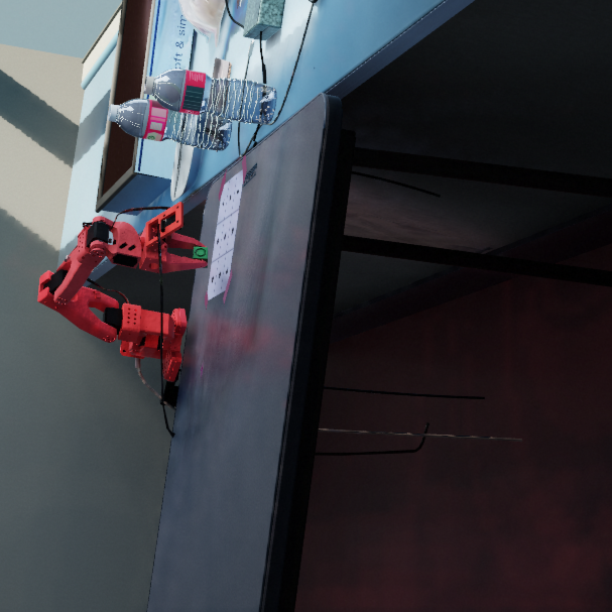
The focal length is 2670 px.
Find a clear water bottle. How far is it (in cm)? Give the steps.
Pixel: (188, 85)
Endpoints: (153, 85), (276, 106)
Size in pixels = √((276 - 153)² + (106 - 85)²) = 125 px
True size ≈ 18.6 cm
Depth = focal length · true size / size in pixels = 2670 · 18.6 / 125 = 397.3 cm
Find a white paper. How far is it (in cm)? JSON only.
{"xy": [226, 250], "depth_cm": 397.1}
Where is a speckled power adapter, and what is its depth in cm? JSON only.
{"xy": [256, 21], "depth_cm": 408.0}
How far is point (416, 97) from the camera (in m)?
3.64
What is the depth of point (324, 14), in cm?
376.1
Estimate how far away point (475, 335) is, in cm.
519.7
